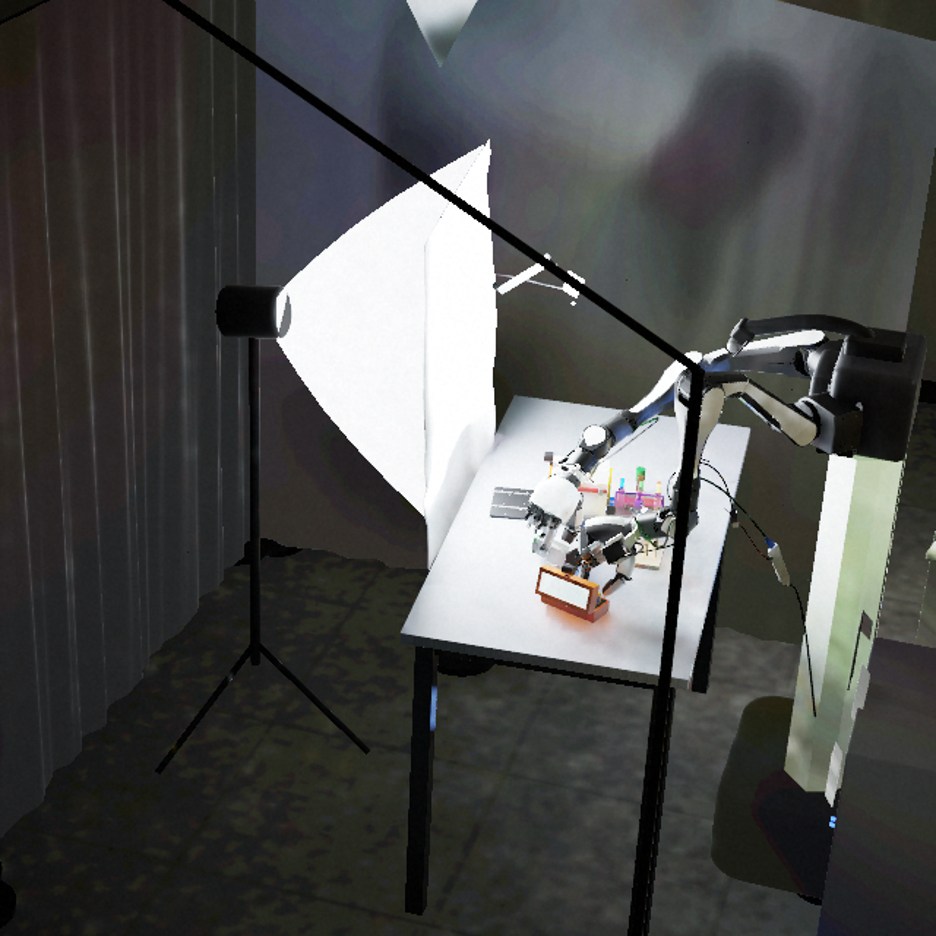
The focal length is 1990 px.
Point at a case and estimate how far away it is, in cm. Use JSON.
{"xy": [562, 595], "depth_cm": 410.5}
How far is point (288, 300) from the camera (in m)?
4.490
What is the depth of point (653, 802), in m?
3.689
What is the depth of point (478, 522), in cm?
446.7
